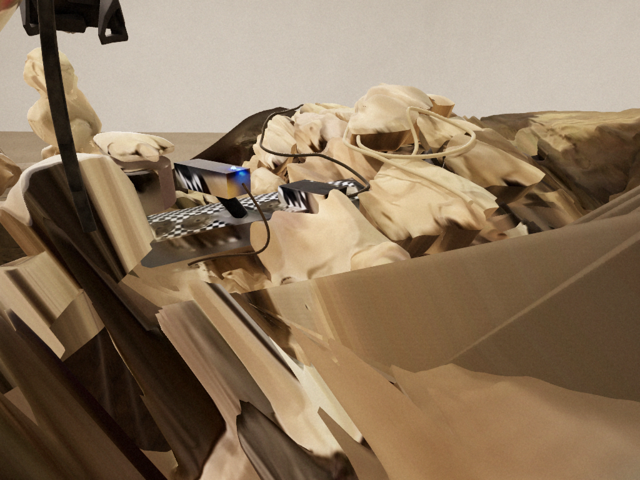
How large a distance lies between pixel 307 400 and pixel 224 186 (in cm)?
22.3

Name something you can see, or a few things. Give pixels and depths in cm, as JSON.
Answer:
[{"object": "black electronic box", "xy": [207, 182], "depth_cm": 33.2}]

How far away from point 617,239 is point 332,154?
39.5 centimetres

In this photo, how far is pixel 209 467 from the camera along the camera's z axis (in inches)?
12.57

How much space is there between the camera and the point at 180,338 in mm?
280

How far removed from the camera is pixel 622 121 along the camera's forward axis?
0.560m

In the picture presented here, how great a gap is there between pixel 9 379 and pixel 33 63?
414 millimetres

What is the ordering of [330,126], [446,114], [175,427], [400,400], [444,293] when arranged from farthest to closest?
[446,114]
[330,126]
[175,427]
[444,293]
[400,400]

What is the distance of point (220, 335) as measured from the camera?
288 mm

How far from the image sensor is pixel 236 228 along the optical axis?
1.205 feet

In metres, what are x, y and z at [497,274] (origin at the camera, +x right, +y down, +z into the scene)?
(0.115, 0.023, 0.203)

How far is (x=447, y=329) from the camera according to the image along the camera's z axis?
0.765ft

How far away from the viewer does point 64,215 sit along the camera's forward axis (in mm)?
258

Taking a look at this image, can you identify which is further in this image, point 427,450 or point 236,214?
point 236,214

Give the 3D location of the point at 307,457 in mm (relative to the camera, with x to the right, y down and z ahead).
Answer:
(-11, 183, 262)

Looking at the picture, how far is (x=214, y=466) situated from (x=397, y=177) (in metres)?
0.380

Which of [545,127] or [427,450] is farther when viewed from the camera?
[545,127]

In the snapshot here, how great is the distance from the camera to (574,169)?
1.870 feet
